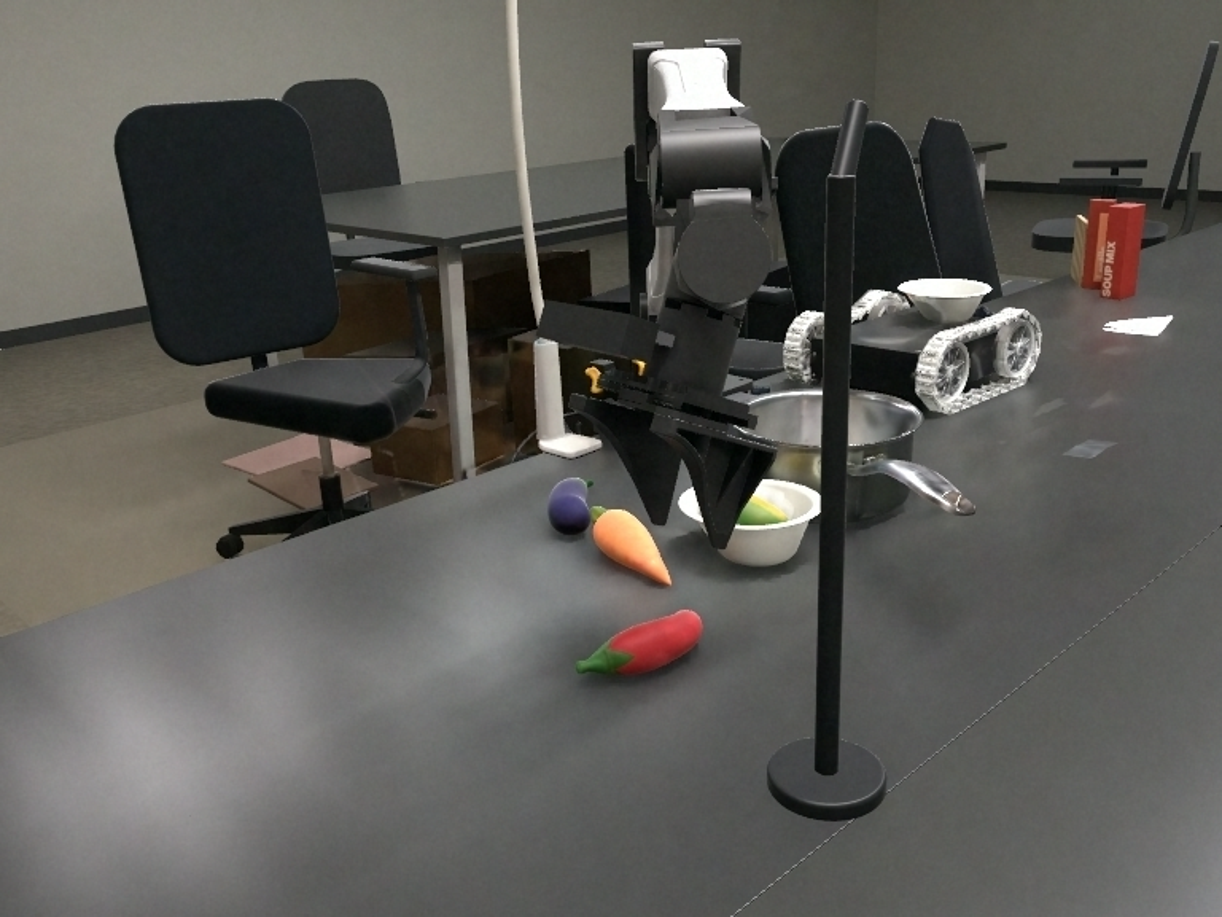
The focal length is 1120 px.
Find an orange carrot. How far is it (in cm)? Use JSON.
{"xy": [619, 526], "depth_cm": 95.8}
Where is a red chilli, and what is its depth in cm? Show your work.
Location: (677, 632)
Edge pixels: (632, 627), (647, 671)
Span in pixels = sqrt((647 - 632)**2 + (671 - 627)**2) = 46 px
Actual span ~ 3.2 cm
Distance = focal length * actual span / span in pixels = 1120 * 3.2 / 46 = 77.9 cm
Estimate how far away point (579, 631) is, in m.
0.862
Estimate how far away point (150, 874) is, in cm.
61.9
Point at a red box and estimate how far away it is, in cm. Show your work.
Location: (1122, 226)
Edge pixels: (1117, 299), (1127, 204)
Span in pixels = sqrt((1127 - 1117)**2 + (299 - 204)**2) = 96 px
Actual span ~ 15.3 cm
Distance = focal length * actual span / span in pixels = 1120 * 15.3 / 96 = 178.5 cm
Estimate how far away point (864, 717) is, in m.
0.735
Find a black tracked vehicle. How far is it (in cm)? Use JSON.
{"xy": [942, 368], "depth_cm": 130.6}
